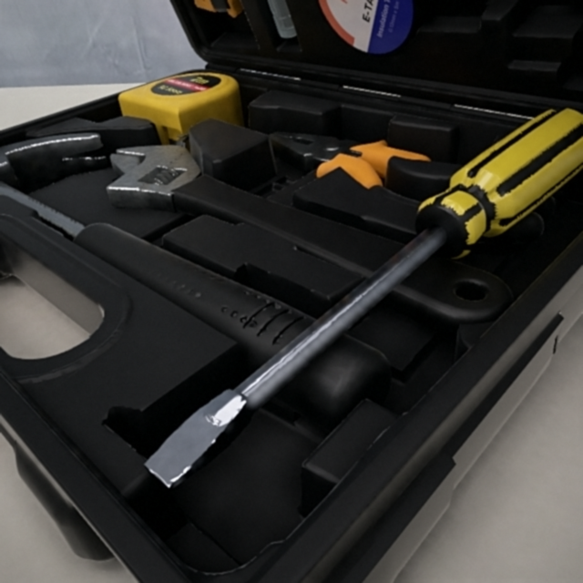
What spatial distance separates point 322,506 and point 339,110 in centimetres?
21.4

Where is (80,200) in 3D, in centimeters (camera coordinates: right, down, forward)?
(-9.1, -3.9, 23.8)

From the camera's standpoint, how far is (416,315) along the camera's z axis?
0.505 feet

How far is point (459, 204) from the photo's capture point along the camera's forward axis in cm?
14.8

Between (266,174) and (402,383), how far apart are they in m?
0.132

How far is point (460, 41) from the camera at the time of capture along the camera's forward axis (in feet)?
0.705

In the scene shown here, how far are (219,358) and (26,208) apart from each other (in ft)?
0.396

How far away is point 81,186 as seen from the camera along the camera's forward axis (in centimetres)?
25.1

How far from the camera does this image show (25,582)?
0.382 ft

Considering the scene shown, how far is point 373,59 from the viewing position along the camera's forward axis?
251mm

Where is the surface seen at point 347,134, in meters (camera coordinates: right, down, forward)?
(0.028, -0.077, 0.272)

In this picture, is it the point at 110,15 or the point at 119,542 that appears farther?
the point at 110,15

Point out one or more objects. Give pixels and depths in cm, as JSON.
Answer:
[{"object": "large screwdriver", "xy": [457, 212], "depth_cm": 14.7}]

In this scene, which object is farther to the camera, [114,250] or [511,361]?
[114,250]

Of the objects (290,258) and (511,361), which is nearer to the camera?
(511,361)

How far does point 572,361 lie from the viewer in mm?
153

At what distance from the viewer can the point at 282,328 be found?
13.3cm

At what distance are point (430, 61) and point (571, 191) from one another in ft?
0.258
